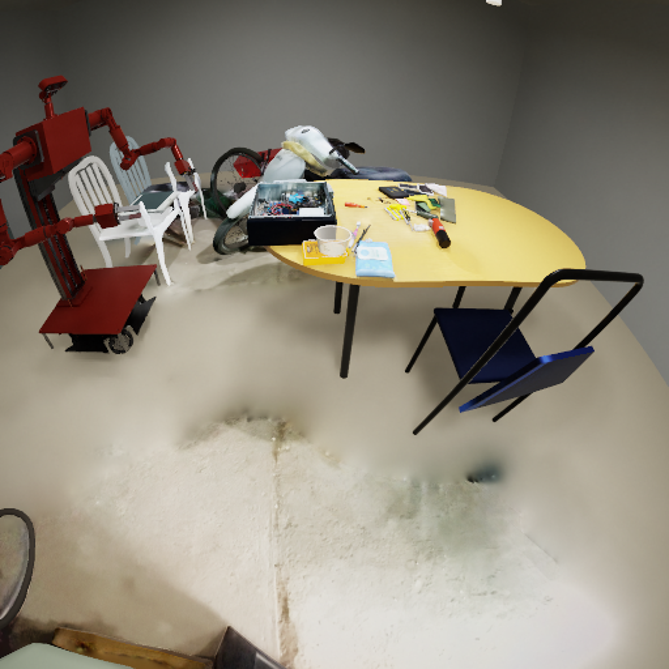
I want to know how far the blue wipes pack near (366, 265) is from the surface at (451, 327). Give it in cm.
47 cm.

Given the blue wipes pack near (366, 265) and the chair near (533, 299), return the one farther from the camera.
The blue wipes pack.

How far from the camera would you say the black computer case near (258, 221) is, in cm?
100 cm.

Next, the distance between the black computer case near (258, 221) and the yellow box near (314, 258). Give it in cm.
22 cm.

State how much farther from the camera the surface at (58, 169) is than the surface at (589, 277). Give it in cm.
29 cm.

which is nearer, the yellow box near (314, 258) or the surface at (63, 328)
The yellow box near (314, 258).

